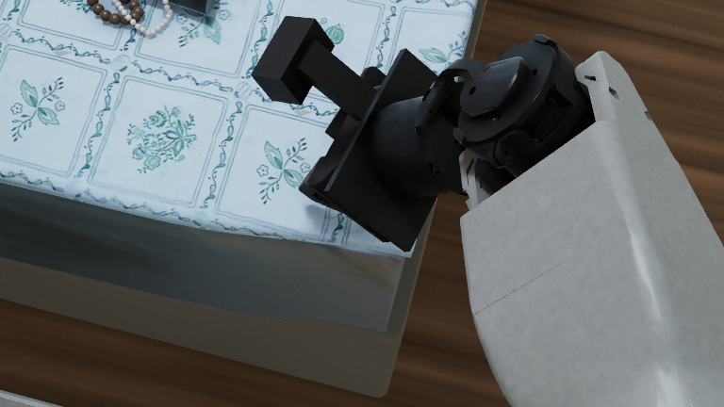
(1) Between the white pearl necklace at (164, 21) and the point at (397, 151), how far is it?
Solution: My estimate is 255 mm.
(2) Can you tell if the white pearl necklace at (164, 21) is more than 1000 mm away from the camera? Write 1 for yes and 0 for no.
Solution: 0
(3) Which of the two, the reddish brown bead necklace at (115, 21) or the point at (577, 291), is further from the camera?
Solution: The reddish brown bead necklace at (115, 21) is the more distant one.
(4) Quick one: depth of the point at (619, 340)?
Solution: Approximately 440 mm.
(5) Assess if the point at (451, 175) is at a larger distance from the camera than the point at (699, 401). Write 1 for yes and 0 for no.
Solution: 1
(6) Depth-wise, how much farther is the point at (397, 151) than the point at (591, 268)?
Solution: The point at (397, 151) is farther by 165 mm.
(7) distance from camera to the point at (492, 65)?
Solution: 560 mm, roughly.
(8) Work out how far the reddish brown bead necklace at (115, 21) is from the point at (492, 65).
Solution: About 337 mm, straight-line.
